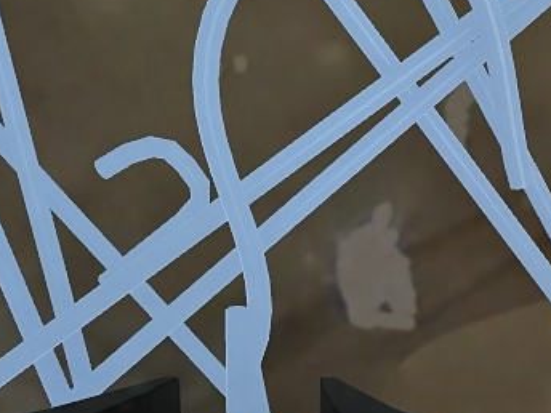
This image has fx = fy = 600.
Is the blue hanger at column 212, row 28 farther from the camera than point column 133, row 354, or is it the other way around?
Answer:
Point column 133, row 354 is the more distant one.
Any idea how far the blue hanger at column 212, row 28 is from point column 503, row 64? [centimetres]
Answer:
I'd say 5.1 cm.
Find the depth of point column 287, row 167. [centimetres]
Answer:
I'd estimate 11.1 cm.
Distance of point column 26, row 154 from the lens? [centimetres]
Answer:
12.4 cm from the camera.
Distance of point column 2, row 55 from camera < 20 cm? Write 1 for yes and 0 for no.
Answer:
1
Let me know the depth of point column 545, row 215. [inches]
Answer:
Roughly 4.9 in.
